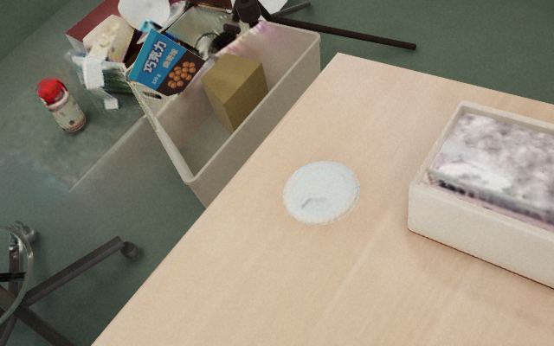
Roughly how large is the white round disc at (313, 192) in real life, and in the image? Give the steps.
Actual size ≈ 7.5 cm
Edge pixels: (283, 192), (359, 192)
Size in the image = 359 − 283 = 76 px
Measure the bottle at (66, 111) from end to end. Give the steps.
Actual size ≈ 18.8 cm
Edge pixels: (44, 79), (78, 129)
Size in the image = √((78 − 44)² + (129 − 79)²) = 60 px
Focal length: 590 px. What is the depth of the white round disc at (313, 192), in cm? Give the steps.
Distance = focal length × actual size ÷ size in the image = 590 × 7.5 ÷ 76 = 58.2 cm
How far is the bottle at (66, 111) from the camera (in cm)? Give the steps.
Distance = focal length × actual size ÷ size in the image = 590 × 18.8 ÷ 60 = 184.9 cm
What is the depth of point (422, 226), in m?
0.519
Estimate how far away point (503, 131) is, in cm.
52.5
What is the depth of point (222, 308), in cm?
52.6
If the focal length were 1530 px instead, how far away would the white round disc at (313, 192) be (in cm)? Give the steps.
Distance = focal length × actual size ÷ size in the image = 1530 × 7.5 ÷ 76 = 151.0 cm
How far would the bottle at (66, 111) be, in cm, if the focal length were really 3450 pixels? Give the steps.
Distance = focal length × actual size ÷ size in the image = 3450 × 18.8 ÷ 60 = 1081.0 cm
